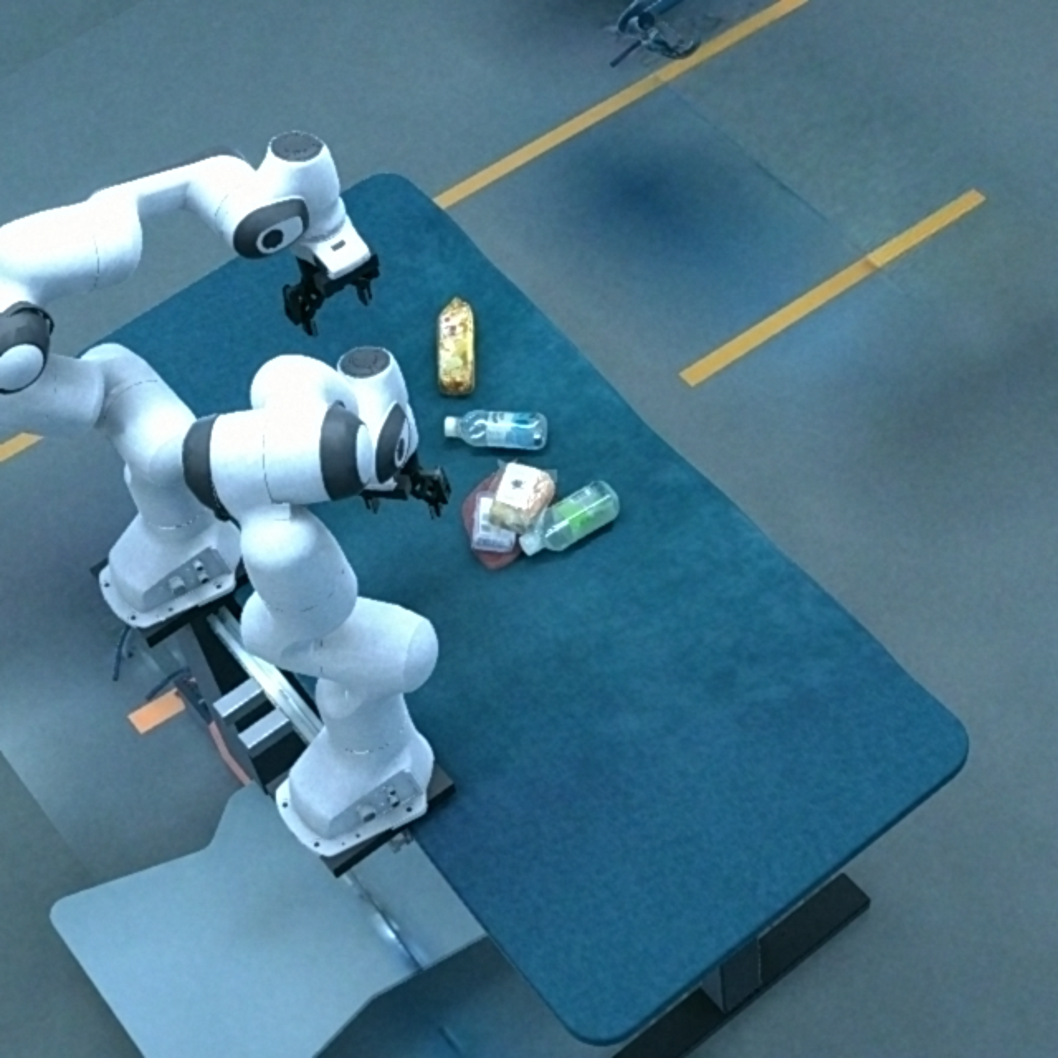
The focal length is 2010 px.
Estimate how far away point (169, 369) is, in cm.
331.0
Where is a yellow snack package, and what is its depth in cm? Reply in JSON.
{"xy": [455, 339], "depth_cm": 323.5}
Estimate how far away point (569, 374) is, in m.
3.206
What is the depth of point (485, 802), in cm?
276.2
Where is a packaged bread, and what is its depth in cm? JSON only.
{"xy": [513, 509], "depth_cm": 294.9}
